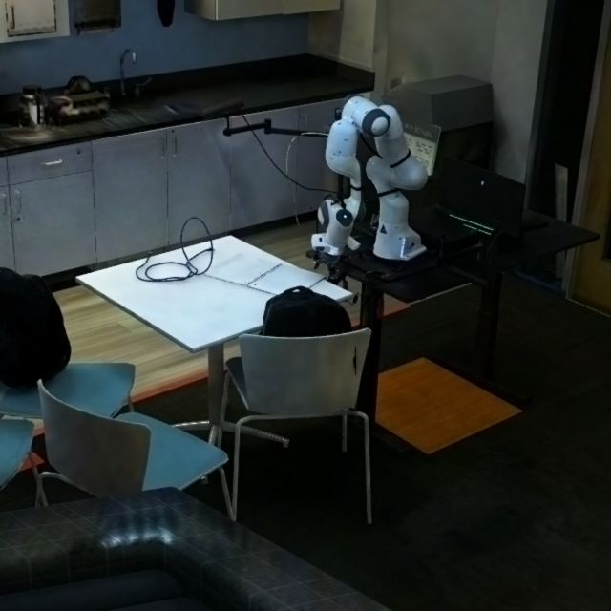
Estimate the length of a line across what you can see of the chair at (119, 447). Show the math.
Real size: about 58.3 cm
Opposite edges: (45, 443), (228, 455)
Apparent size = sqrt((228 - 45)^2 + (455 - 443)^2) = 183 px
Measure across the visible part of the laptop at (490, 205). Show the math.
Real size: about 48.0 cm
Opposite edges: (440, 188), (547, 225)
Apparent size = sqrt((547 - 440)^2 + (225 - 188)^2) = 113 px
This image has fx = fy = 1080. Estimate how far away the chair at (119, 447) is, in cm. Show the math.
Distance from the camera = focal length * real size / apparent size = 1080 * 58.3 / 183 = 344.1 cm
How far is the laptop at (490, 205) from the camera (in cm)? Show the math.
Distance from the camera = focal length * real size / apparent size = 1080 * 48.0 / 113 = 458.8 cm
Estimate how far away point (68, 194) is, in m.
5.556
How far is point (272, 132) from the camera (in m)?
4.579
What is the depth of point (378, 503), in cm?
411.3
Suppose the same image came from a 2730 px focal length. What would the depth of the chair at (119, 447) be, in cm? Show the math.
Distance from the camera = focal length * real size / apparent size = 2730 * 58.3 / 183 = 869.7 cm
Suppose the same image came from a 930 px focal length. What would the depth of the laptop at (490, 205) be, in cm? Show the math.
Distance from the camera = focal length * real size / apparent size = 930 * 48.0 / 113 = 395.0 cm
